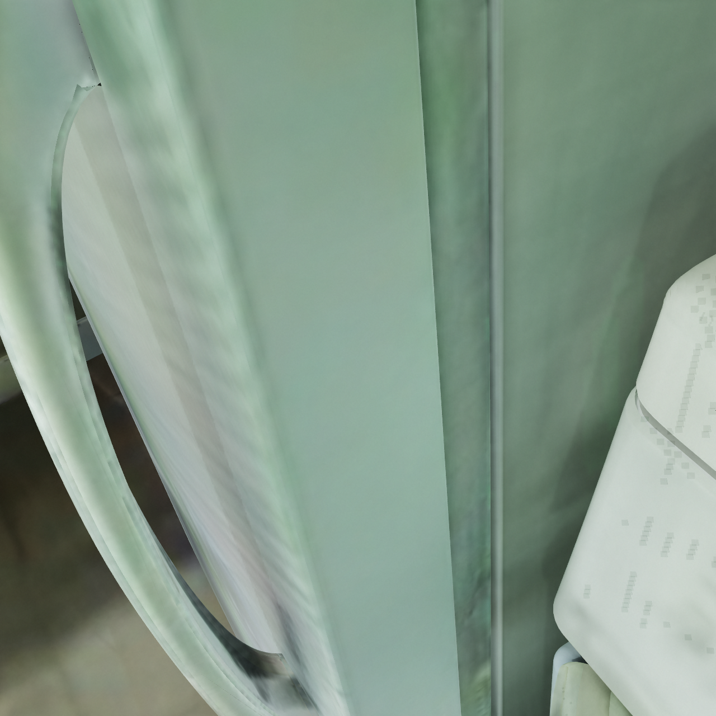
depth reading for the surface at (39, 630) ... 119.1 centimeters.
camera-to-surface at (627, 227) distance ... 22.6 centimeters.
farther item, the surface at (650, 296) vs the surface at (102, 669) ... The surface at (102, 669).
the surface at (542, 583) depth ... 33.5 centimeters.
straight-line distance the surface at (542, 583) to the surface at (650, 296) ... 13.6 centimeters.
